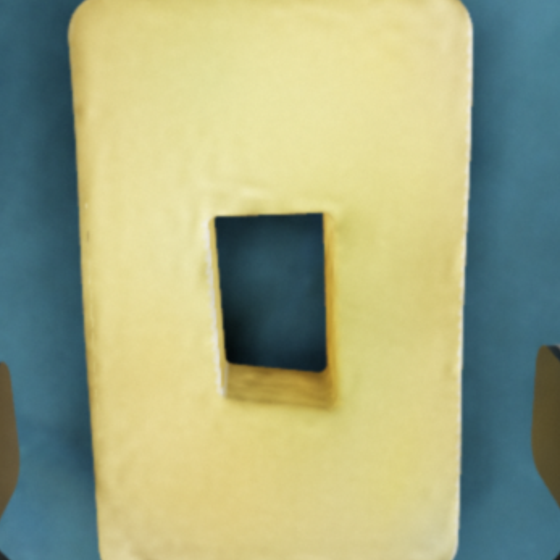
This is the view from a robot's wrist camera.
the yellow block at (331, 144) depth (from camera): 16 centimetres.
the spot at pixel (367, 260) depth (from camera): 17 centimetres.
the spot at pixel (37, 18) depth (from camera): 18 centimetres.
the spot at pixel (141, 367) depth (from camera): 17 centimetres.
